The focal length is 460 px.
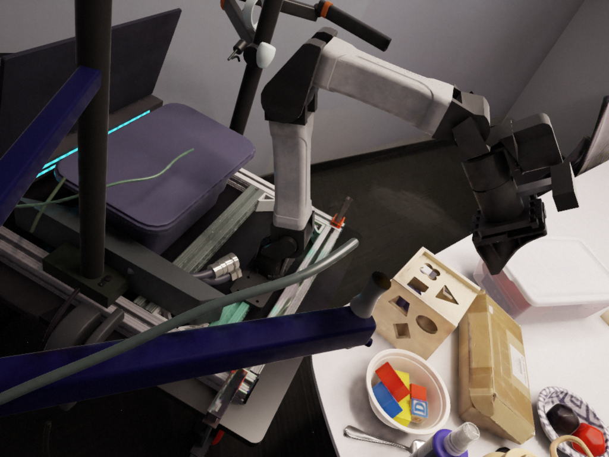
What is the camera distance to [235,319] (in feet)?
2.624

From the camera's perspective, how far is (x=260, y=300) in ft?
2.748

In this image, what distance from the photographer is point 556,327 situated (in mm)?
1118

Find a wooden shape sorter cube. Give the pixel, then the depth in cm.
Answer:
(416, 333), 87.0 cm

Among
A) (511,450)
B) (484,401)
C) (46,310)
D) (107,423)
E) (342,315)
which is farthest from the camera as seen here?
(107,423)

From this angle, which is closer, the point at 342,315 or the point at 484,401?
the point at 342,315

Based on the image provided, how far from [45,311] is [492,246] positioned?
704mm

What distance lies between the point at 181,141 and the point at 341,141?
1.769 meters

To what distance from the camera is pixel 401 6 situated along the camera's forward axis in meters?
2.100

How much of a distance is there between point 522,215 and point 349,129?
196.4 cm

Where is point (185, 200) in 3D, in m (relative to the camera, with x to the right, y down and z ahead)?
(-0.202, -0.047, 0.778)

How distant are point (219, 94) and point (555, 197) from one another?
1.416m

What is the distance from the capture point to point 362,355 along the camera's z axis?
0.879 m

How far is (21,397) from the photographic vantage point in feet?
0.723

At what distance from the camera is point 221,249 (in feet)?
3.146

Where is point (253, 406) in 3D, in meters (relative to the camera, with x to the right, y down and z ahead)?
(-0.082, 0.284, 0.737)

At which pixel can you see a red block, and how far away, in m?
(389, 375), 0.799 m

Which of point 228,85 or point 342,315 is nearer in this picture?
point 342,315

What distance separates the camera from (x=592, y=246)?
1.465 metres

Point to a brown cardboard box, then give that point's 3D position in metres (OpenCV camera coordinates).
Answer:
[507, 408], at (0.351, 0.312, 0.797)
